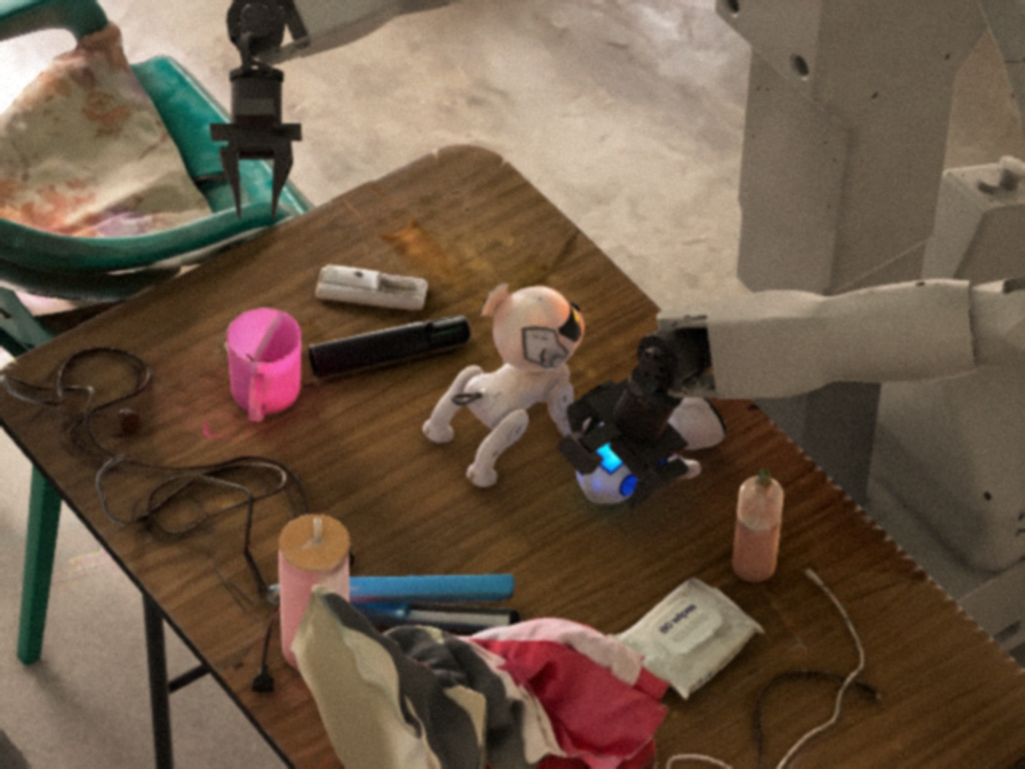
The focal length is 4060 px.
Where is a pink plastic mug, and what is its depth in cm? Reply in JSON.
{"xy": [281, 377], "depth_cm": 453.3}
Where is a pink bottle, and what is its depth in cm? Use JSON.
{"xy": [766, 500], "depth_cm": 434.7}
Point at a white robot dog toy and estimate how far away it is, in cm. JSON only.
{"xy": [522, 334], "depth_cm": 439.7}
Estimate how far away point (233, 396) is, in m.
4.599
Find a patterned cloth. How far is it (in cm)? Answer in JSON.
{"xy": [530, 672], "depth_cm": 414.7}
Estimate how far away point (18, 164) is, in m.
5.076
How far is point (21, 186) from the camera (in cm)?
506.7
